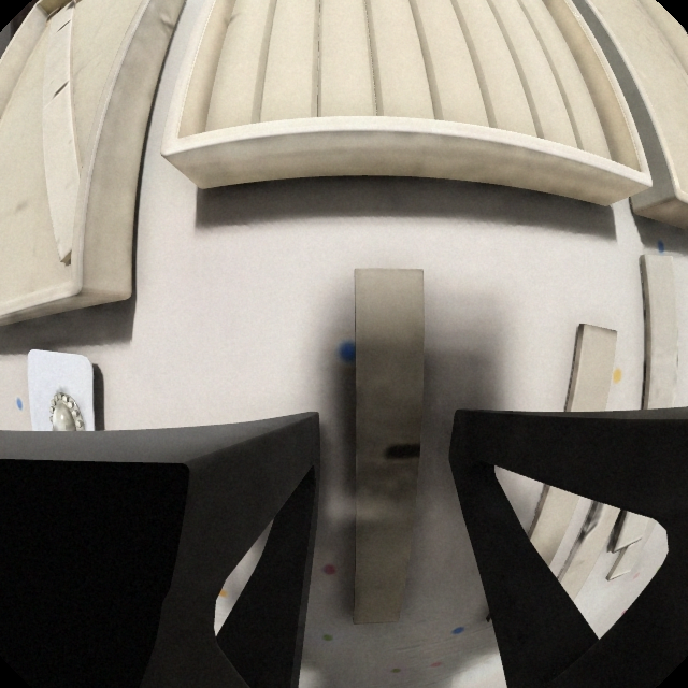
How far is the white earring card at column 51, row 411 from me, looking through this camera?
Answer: 8 cm
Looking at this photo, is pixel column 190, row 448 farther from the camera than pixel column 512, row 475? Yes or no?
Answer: No
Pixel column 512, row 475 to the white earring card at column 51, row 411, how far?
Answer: 15 cm
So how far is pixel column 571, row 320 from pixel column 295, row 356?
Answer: 8 cm
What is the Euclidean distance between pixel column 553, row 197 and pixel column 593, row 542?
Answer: 13 cm
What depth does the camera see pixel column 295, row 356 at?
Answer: 8 cm
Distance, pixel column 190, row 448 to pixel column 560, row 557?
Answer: 14 cm
